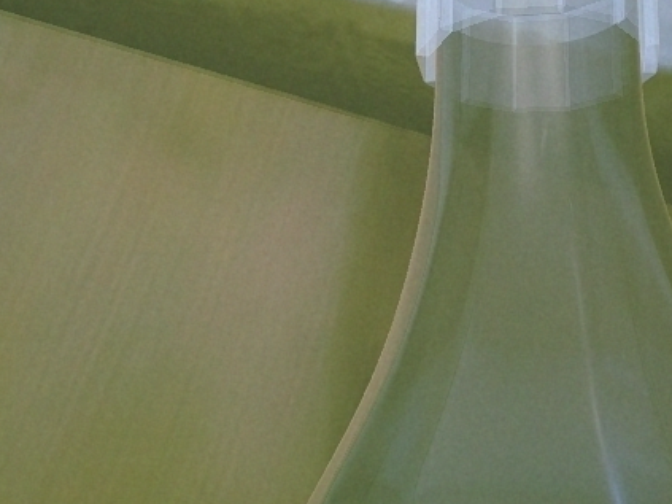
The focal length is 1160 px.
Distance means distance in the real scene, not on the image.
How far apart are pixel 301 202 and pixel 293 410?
3.6cm

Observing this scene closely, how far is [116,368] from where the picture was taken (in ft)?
0.63

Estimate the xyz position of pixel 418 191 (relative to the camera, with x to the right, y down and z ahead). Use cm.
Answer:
(1.4, -1.1, 20.4)

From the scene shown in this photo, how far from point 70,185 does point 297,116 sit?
4.2 cm

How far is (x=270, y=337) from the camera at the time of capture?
0.641 feet

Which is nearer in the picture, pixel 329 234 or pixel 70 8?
pixel 329 234

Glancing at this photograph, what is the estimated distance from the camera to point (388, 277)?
20.0cm

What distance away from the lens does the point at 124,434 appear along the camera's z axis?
19.0 cm

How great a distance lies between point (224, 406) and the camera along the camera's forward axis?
0.19 m

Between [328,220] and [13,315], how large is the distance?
5.6cm

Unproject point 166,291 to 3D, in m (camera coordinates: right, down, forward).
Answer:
(-0.029, 0.007, 0.196)

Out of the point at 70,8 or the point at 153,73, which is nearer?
the point at 153,73

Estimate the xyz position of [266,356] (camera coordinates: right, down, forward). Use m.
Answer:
(-0.012, 0.017, 0.195)

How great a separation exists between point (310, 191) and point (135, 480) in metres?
0.06

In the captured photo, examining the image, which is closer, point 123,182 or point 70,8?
point 123,182

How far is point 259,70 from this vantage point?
267 millimetres

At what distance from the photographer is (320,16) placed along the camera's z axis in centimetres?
23.5

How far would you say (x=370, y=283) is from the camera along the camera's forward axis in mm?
199

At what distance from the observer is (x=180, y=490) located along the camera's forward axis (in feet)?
0.62

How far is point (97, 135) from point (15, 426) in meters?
0.05

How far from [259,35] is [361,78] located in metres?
0.03
